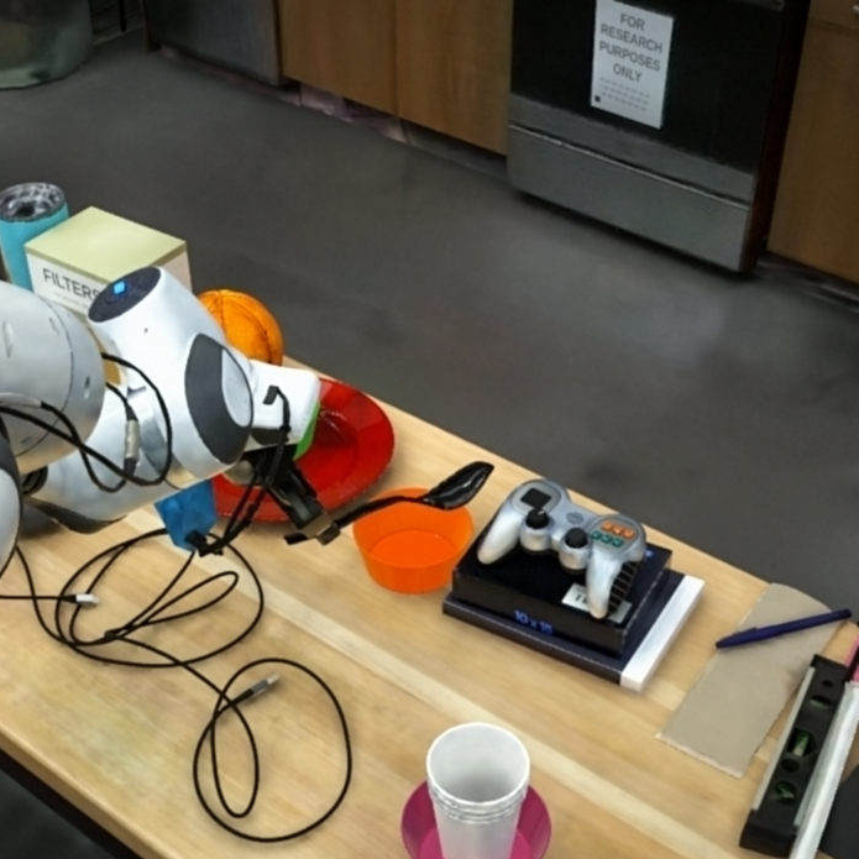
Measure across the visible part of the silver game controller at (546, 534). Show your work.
Actual span ≈ 14.4 cm
Endpoints: (496, 510), (633, 576)
Span in the image = √((633 − 496)² + (576 − 510)²) = 152 px
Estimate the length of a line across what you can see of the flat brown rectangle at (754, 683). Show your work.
Actual span ≈ 8.0 cm
Endpoints: (713, 657), (786, 704)
Span in the image = √((786 − 713)² + (704 − 657)²) = 87 px
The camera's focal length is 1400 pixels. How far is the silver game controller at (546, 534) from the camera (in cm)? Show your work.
Depth = focal length × actual span / span in the image = 1400 × 14.4 / 152 = 132.6 cm
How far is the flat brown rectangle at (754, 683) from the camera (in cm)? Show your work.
Depth = focal length × actual span / span in the image = 1400 × 8.0 / 87 = 128.7 cm
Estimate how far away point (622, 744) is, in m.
1.234
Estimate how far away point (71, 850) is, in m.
2.314
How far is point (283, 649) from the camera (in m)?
1.335
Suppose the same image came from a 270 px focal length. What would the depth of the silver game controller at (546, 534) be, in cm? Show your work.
Depth = focal length × actual span / span in the image = 270 × 14.4 / 152 = 25.6 cm
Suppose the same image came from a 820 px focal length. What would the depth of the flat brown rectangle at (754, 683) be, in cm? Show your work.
Depth = focal length × actual span / span in the image = 820 × 8.0 / 87 = 75.4 cm
